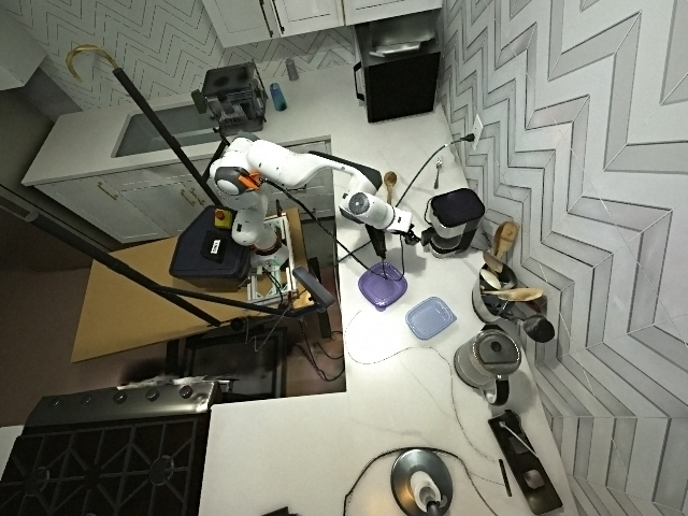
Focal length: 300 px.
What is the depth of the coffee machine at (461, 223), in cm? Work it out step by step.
Actual span ≈ 16.1 cm
Endpoints: (432, 223), (479, 223)
Apparent span = 479 − 432 = 47 px
Depth = focal length × actual span / apparent span = 300 × 16.1 / 47 = 102.8 cm
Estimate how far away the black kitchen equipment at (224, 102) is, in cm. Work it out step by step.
Actual span ≈ 42.9 cm
Endpoints: (197, 109), (265, 92)
Apparent span = √((265 − 197)² + (109 − 92)²) = 70 px
Depth = focal length × actual span / apparent span = 300 × 42.9 / 70 = 183.9 cm
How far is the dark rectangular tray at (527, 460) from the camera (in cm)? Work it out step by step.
Actual span ≈ 9.0 cm
Endpoints: (510, 469), (538, 456)
Apparent span = √((538 − 510)² + (469 − 456)²) = 31 px
Depth = focal length × actual span / apparent span = 300 × 9.0 / 31 = 87.1 cm
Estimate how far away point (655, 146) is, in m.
0.504
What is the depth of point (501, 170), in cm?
106.2
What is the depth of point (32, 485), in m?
1.060
